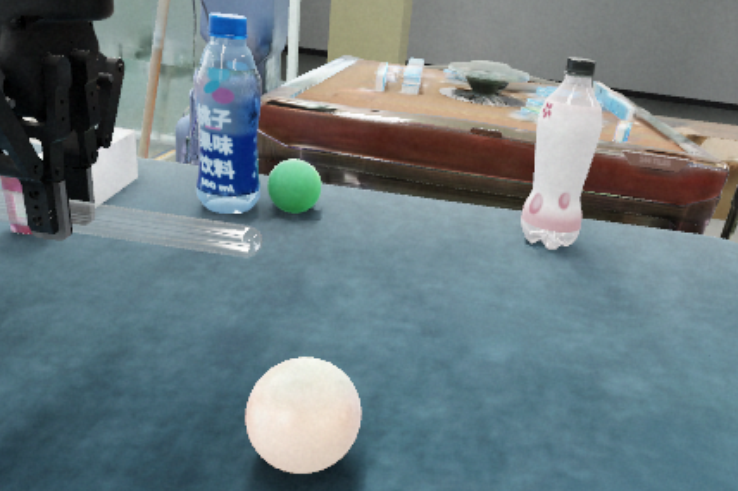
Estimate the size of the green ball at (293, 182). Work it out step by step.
Physical size ≈ 6.2 cm
Edges: (293, 158), (293, 213)
Apparent size = 213 − 158 = 55 px
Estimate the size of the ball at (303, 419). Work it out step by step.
Physical size ≈ 6.1 cm
Edges: (303, 358), (303, 473)
Apparent size = 473 − 358 = 115 px
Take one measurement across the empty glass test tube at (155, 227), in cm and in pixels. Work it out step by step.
Physical size ≈ 11.6 cm
Edges: (71, 215), (261, 243)
Apparent size = √((261 − 71)² + (243 − 215)²) = 192 px
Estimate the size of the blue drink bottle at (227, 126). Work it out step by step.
Physical size ≈ 18.4 cm
Edges: (227, 37), (227, 213)
Apparent size = 213 − 37 = 176 px
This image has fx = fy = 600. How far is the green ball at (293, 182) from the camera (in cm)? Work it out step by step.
Depth = focal length × physical size ÷ apparent size = 600 × 6.2 ÷ 55 = 67.6 cm
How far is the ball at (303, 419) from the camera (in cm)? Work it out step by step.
Depth = focal length × physical size ÷ apparent size = 600 × 6.1 ÷ 115 = 31.8 cm
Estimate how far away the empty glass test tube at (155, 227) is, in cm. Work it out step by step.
Depth = focal length × physical size ÷ apparent size = 600 × 11.6 ÷ 192 = 36.2 cm
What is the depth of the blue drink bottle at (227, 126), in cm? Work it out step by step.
Depth = focal length × physical size ÷ apparent size = 600 × 18.4 ÷ 176 = 62.7 cm
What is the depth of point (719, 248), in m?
0.757
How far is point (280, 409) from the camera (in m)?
0.311
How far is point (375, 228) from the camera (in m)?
0.687
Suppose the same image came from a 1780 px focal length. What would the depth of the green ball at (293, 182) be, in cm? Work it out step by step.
Depth = focal length × physical size ÷ apparent size = 1780 × 6.2 ÷ 55 = 200.7 cm
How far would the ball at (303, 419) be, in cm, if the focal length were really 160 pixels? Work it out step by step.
Depth = focal length × physical size ÷ apparent size = 160 × 6.1 ÷ 115 = 8.5 cm
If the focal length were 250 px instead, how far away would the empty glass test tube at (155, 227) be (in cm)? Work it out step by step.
Depth = focal length × physical size ÷ apparent size = 250 × 11.6 ÷ 192 = 15.1 cm
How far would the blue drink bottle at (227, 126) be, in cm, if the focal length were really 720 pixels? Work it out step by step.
Depth = focal length × physical size ÷ apparent size = 720 × 18.4 ÷ 176 = 75.3 cm
